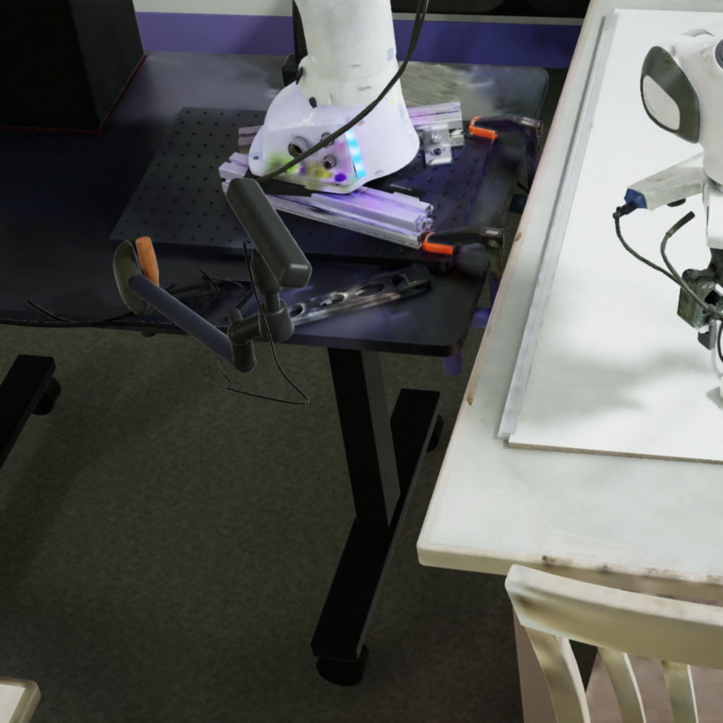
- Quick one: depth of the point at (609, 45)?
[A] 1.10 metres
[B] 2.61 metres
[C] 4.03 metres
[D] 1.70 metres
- [B]
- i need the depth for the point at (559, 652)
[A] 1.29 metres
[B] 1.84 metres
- [B]
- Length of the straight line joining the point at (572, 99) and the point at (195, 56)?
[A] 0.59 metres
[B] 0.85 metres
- [A]
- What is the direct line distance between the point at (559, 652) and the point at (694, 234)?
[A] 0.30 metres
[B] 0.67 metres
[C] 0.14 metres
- [B]
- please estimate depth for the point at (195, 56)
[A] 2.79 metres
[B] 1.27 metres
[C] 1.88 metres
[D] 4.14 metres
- [A]
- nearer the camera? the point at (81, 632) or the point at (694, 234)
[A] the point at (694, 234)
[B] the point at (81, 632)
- [A]
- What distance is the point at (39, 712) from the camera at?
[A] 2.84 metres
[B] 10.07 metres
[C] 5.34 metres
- [A]
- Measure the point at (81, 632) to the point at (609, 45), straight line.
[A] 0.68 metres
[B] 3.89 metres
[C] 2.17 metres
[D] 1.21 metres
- [D]
